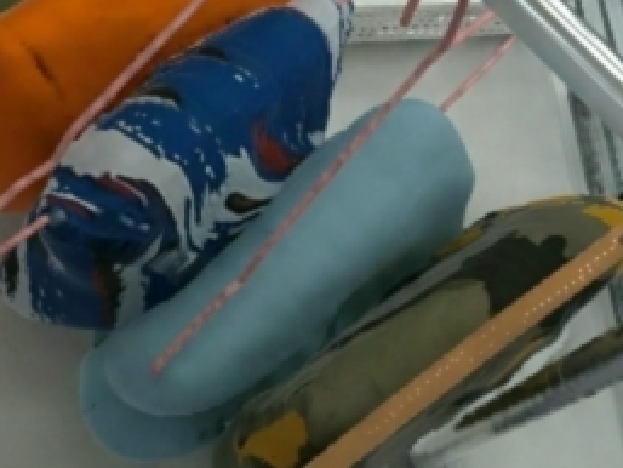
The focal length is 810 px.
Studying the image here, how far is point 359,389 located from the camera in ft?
1.212

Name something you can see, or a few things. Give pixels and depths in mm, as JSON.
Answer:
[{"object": "dark blue patterned garment", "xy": [224, 158], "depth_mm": 463}, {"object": "orange hanger", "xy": [408, 398], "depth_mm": 331}, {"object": "pink hanger", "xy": [183, 18], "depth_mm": 374}]

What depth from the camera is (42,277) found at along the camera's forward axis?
51.3 centimetres

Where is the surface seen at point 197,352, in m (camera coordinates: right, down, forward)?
(-0.060, 0.062, 0.430)

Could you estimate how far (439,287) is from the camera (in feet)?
1.372

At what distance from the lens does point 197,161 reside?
1.467 feet

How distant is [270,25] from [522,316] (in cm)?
25.3

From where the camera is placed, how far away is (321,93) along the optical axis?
0.528 metres

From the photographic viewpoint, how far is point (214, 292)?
445 mm

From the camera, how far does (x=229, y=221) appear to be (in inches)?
19.52

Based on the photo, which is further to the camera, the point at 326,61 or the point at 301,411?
the point at 326,61

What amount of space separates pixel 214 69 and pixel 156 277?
129 millimetres

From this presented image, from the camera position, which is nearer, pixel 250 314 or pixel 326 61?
pixel 250 314

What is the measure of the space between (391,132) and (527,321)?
0.611 ft

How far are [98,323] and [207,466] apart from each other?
0.155m

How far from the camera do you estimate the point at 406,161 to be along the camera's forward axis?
0.482 meters

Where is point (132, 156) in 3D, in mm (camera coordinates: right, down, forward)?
(-95, -41, 426)
